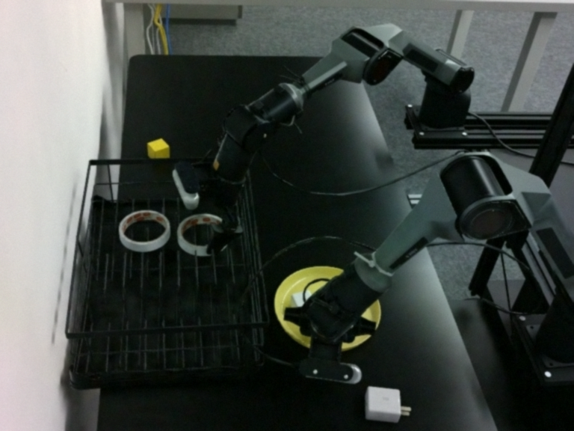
Give me the depth of the white tape roll at <206, 218>. Give it in centimetres.

125 cm, roughly.

What distance is the white power adapter at <389, 410> from the camera at, in centimetres?

The camera is 103 cm from the white power adapter at <389, 410>.

Estimate the camera's range to the black dish rack at <140, 304>. Give it in centimetres.

Its depth is about 116 cm.

depth from camera for point <477, 327>
Give it in centimetres.

About 181 cm from the camera.

